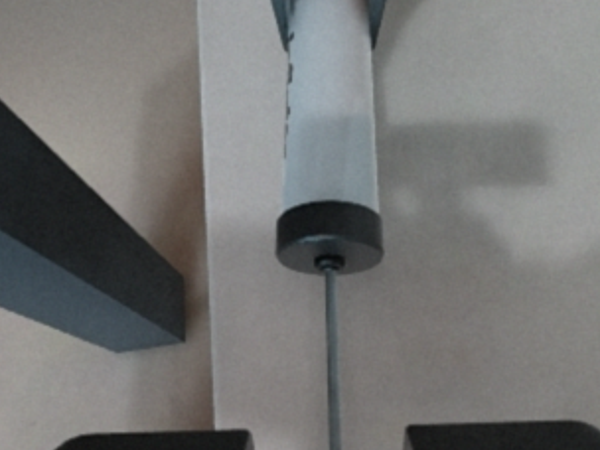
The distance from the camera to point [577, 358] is 0.18 metres.
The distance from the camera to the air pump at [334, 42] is 0.18 metres.
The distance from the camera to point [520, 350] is 0.19 metres.
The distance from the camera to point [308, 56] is 0.18 metres.
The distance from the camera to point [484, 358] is 0.19 metres.
